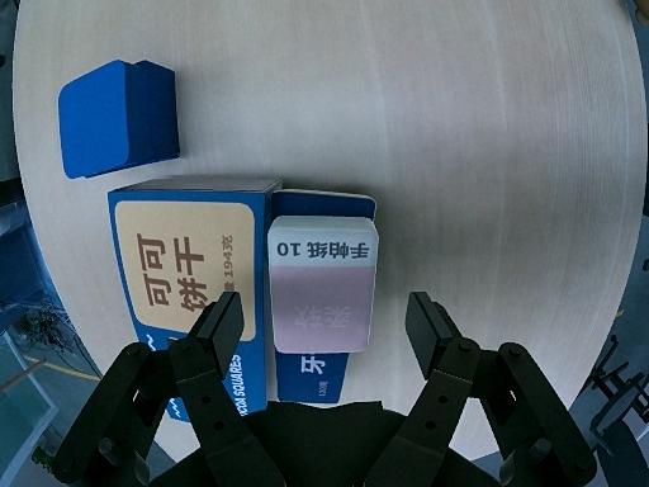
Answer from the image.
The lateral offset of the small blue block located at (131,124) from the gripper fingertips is 101 millimeters left.
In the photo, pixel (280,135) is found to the left of the gripper.
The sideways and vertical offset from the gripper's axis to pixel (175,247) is 83 millimeters left and 22 millimeters up.
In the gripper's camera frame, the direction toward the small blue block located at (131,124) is up.
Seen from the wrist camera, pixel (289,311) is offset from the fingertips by 18 millimeters left.
